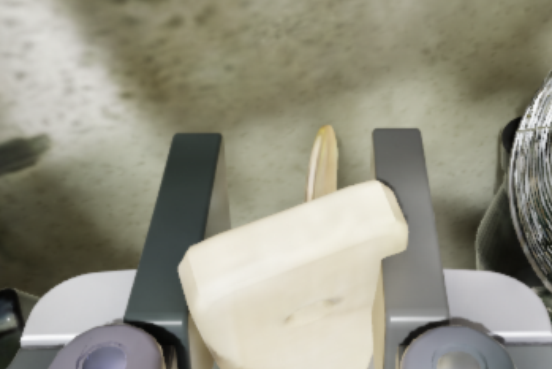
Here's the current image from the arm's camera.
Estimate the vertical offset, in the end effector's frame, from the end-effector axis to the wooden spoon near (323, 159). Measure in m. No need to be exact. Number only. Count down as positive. 0.15
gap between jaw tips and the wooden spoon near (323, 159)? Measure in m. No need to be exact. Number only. 0.26
